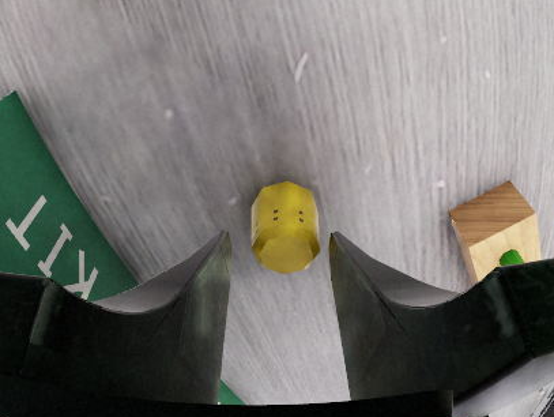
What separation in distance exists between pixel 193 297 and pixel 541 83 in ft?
0.485

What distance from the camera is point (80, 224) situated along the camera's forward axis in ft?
0.522

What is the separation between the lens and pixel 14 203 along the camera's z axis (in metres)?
0.122

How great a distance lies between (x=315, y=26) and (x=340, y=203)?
7.3cm

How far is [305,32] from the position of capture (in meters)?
0.122

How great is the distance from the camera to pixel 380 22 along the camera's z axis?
119 mm

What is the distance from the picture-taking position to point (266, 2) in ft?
0.379

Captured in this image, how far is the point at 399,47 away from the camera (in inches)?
4.88

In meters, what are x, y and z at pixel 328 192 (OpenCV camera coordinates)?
(0.021, -0.006, 0.160)

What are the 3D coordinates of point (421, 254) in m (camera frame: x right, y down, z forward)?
(0.068, 0.023, 0.182)

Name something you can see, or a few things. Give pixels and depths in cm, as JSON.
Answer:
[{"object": "yellow faceted cylinder", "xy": [283, 225], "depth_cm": 13.7}, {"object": "wooden block", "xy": [485, 218], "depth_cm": 15.1}]

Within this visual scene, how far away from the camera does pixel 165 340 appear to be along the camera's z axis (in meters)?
0.075

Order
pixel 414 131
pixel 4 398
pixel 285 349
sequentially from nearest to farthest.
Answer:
pixel 4 398 < pixel 414 131 < pixel 285 349

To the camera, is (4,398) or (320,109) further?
(320,109)

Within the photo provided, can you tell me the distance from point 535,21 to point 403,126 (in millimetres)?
67

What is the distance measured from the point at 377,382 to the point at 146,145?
0.378 ft

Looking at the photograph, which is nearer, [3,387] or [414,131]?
[3,387]

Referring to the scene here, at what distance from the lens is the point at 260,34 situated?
0.401 ft
